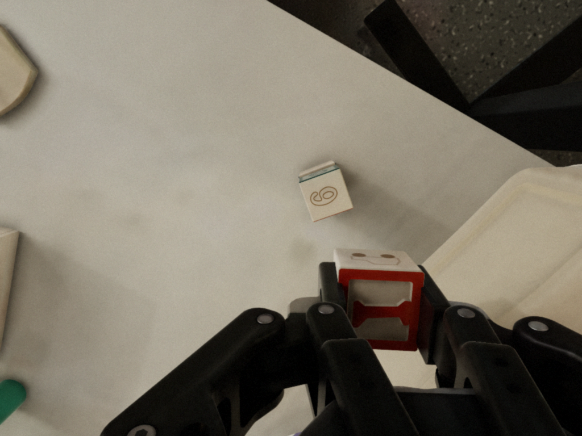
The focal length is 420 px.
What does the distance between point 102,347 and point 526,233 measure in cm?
35.5

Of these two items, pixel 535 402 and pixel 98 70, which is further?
pixel 98 70

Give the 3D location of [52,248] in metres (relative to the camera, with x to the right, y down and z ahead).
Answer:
(-0.208, 0.026, 0.363)

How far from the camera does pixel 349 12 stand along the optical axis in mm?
994

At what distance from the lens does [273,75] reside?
330mm

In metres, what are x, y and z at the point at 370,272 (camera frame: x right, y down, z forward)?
(0.028, 0.019, 0.146)

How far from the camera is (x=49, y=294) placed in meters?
0.37

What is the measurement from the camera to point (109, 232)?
1.178ft

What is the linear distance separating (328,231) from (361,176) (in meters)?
0.05

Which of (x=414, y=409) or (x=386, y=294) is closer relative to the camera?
(x=414, y=409)

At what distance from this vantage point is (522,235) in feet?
0.75

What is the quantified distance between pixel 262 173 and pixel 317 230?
6.7 centimetres

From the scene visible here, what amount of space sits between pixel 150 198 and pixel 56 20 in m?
0.15

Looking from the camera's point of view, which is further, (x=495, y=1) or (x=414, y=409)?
(x=495, y=1)

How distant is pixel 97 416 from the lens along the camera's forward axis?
1.299 feet

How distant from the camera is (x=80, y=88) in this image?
0.34m

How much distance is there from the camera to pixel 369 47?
1009mm
